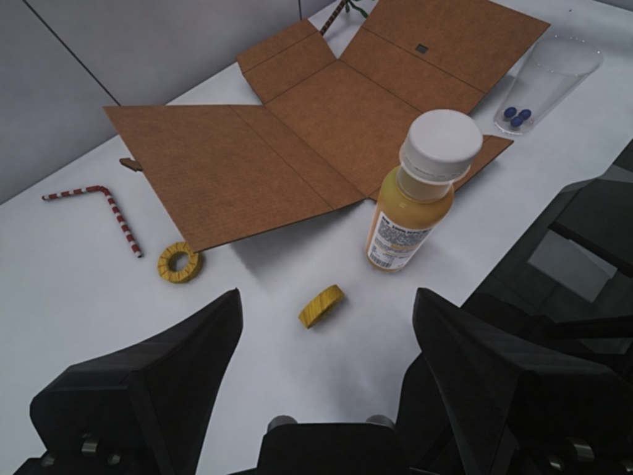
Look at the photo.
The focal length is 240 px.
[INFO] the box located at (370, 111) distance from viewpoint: 40 cm.
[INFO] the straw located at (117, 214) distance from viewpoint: 35 cm.
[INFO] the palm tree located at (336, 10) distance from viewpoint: 46 cm.
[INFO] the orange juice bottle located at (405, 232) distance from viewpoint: 19 cm.
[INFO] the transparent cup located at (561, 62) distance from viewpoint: 31 cm.
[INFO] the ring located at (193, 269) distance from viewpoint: 30 cm.
